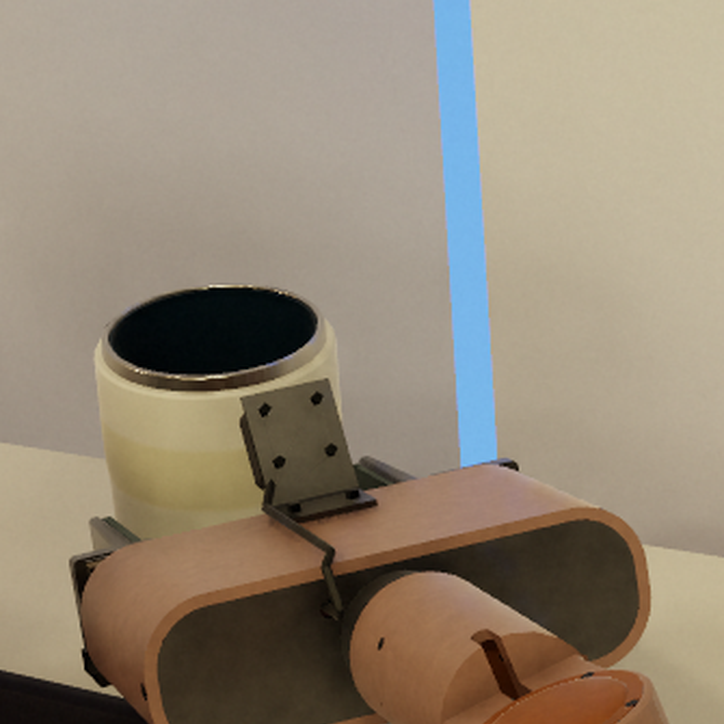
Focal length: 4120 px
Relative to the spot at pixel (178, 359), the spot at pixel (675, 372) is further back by 20 centimeters.
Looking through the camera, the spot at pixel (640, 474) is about 154 centimeters away.
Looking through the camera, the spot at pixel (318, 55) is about 153 centimeters away.
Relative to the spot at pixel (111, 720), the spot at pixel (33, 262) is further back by 31 centimeters.
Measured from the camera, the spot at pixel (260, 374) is 126 centimeters away.
